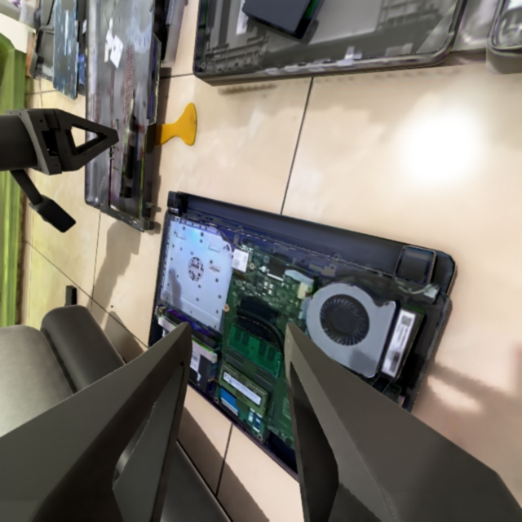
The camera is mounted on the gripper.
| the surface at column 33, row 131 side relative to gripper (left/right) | Left. |
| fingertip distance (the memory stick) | 8.5 inches. |
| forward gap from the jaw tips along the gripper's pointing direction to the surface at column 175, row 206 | 10.5 inches. |
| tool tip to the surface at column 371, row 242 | 6.1 inches. |
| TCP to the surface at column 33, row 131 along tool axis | 9.7 inches. |
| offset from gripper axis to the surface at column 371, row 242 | Right: 3.9 inches; down: 0.4 inches. |
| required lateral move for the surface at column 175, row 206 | Left. |
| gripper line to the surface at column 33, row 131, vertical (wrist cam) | Up: 2.5 inches. |
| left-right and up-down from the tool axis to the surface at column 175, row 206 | Left: 3.5 inches; down: 0.9 inches. |
